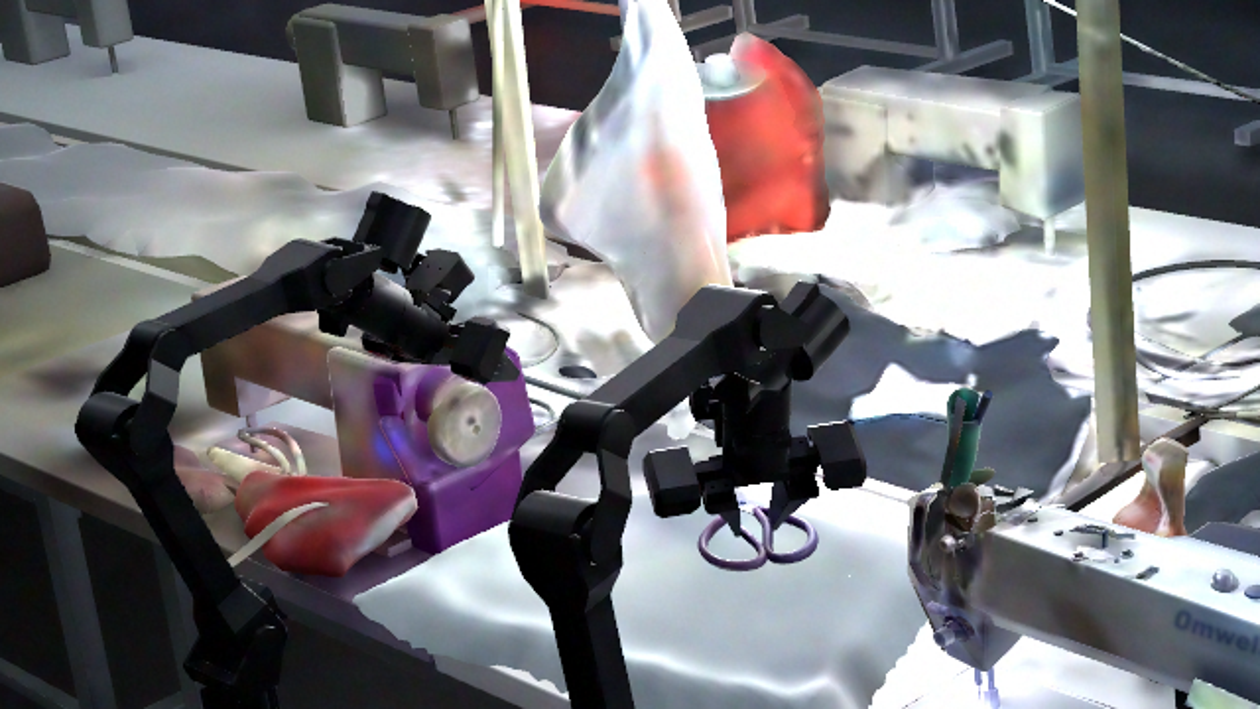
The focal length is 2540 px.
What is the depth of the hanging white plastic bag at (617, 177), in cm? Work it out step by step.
True size: about 21.1 cm
Endpoints: (539, 193), (716, 157)
Size in pixels = sqrt((716 - 539)^2 + (193 - 157)^2) = 181 px
Distance from the camera = focal length * true size / size in pixels = 2540 * 21.1 / 181 = 296.1 cm
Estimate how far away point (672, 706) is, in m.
2.436
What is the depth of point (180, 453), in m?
3.191
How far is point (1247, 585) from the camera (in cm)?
209.1
